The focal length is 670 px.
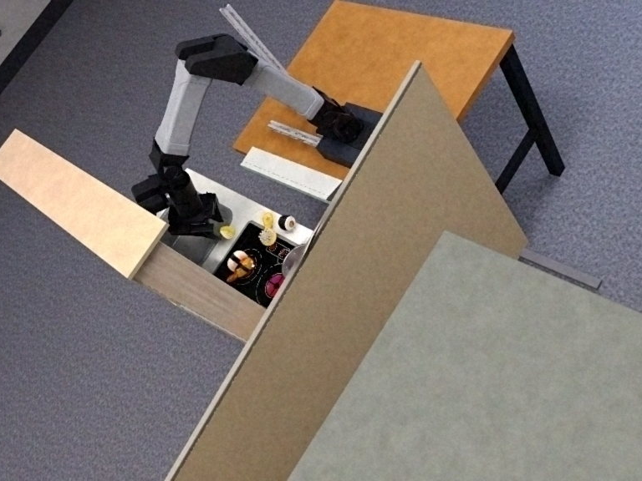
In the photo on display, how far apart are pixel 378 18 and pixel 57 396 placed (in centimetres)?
189.8

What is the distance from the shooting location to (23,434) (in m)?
2.651

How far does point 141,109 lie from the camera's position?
328.5 cm

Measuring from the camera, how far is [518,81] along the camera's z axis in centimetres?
161.5

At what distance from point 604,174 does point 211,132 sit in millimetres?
1682

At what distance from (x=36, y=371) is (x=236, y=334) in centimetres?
183.3

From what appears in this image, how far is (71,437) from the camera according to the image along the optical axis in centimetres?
250.8

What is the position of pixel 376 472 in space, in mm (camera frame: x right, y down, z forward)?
(73, 303, 869)

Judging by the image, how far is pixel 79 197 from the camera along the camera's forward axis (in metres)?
1.233

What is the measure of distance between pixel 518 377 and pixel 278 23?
8.286 ft

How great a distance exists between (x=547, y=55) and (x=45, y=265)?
2323 mm

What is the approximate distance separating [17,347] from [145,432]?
93.6cm

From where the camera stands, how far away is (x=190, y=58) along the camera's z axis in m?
1.248

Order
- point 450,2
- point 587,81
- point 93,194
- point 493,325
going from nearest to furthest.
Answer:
1. point 493,325
2. point 93,194
3. point 587,81
4. point 450,2

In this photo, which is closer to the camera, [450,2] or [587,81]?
[587,81]

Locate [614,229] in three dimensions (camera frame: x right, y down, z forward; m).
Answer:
(0.806, -0.031, 1.792)

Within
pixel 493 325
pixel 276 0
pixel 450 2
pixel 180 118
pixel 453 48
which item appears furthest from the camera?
pixel 276 0

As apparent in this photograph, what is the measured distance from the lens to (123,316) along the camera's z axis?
104.95 inches

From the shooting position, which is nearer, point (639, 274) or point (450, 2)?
point (639, 274)

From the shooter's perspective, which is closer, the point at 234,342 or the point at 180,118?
the point at 180,118

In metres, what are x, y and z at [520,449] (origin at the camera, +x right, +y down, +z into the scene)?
(0.239, 0.251, 0.788)

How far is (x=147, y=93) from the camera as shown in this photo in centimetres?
332.3

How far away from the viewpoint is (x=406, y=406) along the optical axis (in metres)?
0.889
